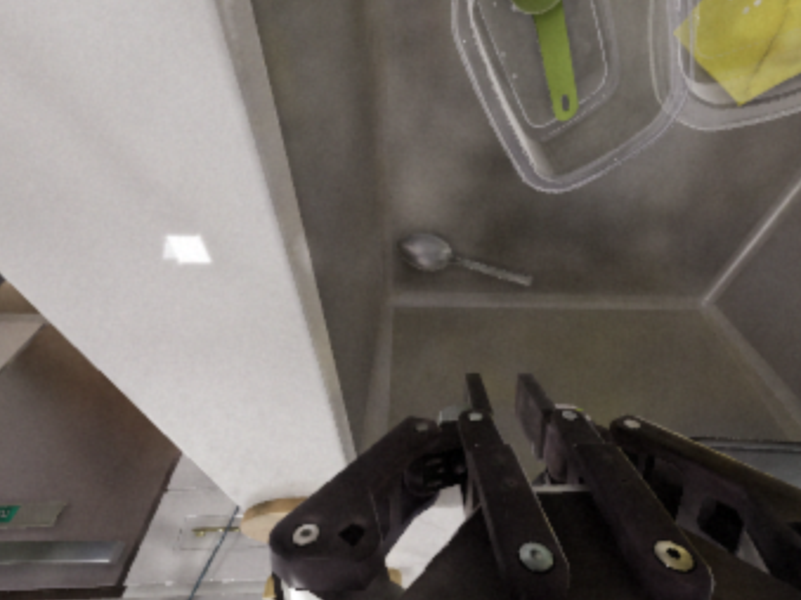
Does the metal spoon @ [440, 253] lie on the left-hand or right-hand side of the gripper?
left
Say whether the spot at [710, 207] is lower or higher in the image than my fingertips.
higher
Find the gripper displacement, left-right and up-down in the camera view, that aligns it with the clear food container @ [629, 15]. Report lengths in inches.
3.9 right / 8.0 up
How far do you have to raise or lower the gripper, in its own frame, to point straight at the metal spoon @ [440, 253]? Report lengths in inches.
1.7 up
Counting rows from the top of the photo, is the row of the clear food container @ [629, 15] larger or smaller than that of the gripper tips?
smaller
